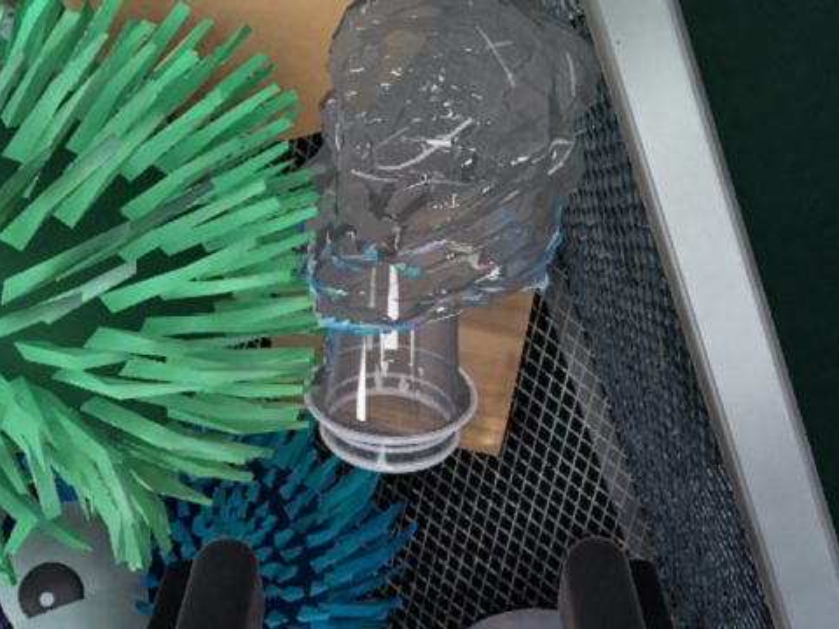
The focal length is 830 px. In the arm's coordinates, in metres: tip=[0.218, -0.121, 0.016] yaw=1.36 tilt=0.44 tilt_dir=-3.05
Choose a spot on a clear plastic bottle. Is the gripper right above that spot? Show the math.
Clear plastic bottle: at (409, 159)
Spot straight below the gripper: (449, 441)
Offset right in the image ≈ 0.000 m
Offset up in the image ≈ 0.060 m
Image right, in the arm's axes = (cos(yaw), sin(yaw)) = (cos(1.36), sin(1.36)) = (0.209, 0.978)
Image up, in the arm's axes = (-sin(yaw), cos(yaw)) = (-0.978, 0.209)
Move = offset right * image right + offset up * image up = 0.000 * (0.209, 0.978) + 0.060 * (-0.978, 0.209) = (-0.059, 0.013) m
New position = tip + move = (0.218, -0.121) + (-0.059, 0.013) = (0.159, -0.108) m
Length of the move = sqrt((-0.059)^2 + 0.013^2) = 0.060 m
Lined up (within 0.02 m)? 0.060 >= 0.02, so no
